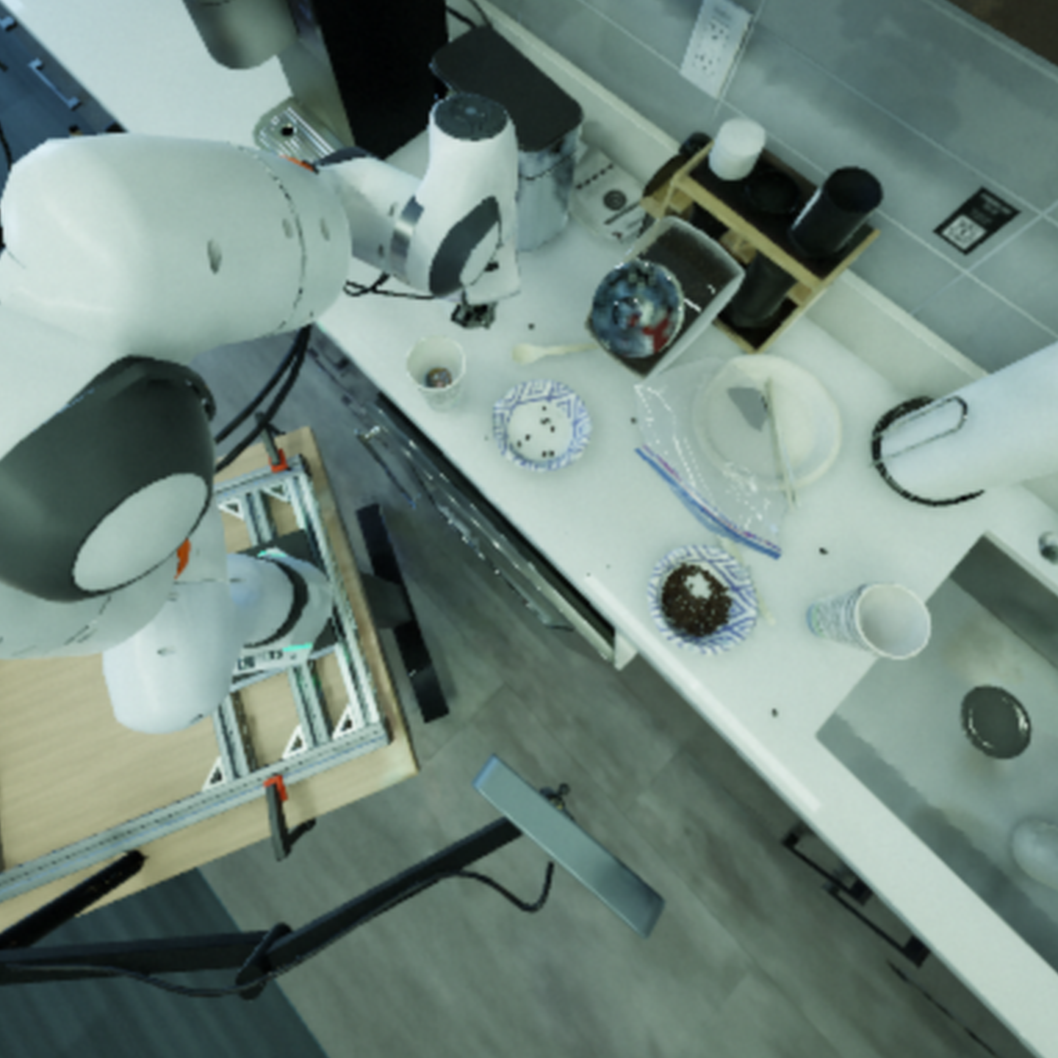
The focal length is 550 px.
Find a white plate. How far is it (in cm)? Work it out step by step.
Pixel: (807, 422)
Edges: (770, 355), (820, 476)
Span in pixels = √((820 − 770)² + (476 − 355)²) = 131 px
True span ≈ 20.5 cm
Depth = focal length × true span / span in pixels = 550 × 20.5 / 131 = 86.1 cm
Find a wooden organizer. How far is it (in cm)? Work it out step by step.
Pixel: (713, 198)
Edges: (684, 166), (816, 298)
Span in pixels = √((816 − 684)² + (298 − 166)²) = 187 px
True span ≈ 25.8 cm
Depth = focal length × true span / span in pixels = 550 × 25.8 / 187 = 75.9 cm
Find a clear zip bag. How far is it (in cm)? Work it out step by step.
Pixel: (735, 480)
Edges: (686, 363), (723, 537)
Span in pixels = √((723 − 686)² + (537 − 363)²) = 178 px
True span ≈ 26.5 cm
Depth = focal length × true span / span in pixels = 550 × 26.5 / 178 = 81.9 cm
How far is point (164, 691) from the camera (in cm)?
48.0
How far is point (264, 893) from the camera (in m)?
1.47
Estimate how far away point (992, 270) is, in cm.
68.1
